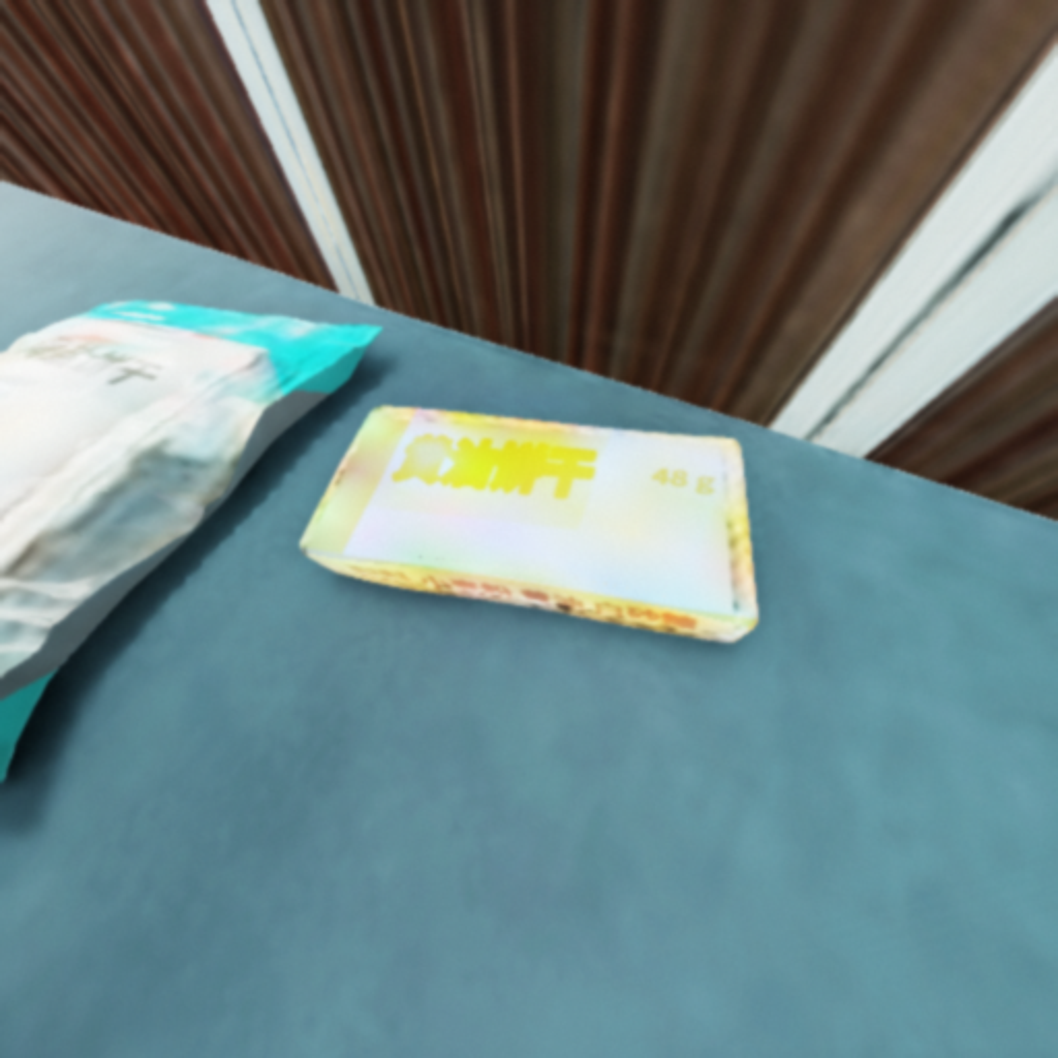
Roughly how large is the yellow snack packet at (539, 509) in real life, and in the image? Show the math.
Actual span: about 14.7 cm
Opposite edges: (334, 475), (749, 544)
Apparent span = sqrt((749 - 334)^2 + (544 - 475)^2) = 421 px
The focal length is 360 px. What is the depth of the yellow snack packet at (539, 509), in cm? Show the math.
Depth = focal length * actual span / apparent span = 360 * 14.7 / 421 = 12.6 cm
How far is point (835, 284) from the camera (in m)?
0.18
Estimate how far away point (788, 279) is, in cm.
18.3
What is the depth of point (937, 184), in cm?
14.1
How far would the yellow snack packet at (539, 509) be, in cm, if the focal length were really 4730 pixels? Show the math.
Depth = focal length * actual span / apparent span = 4730 * 14.7 / 421 = 165.2 cm
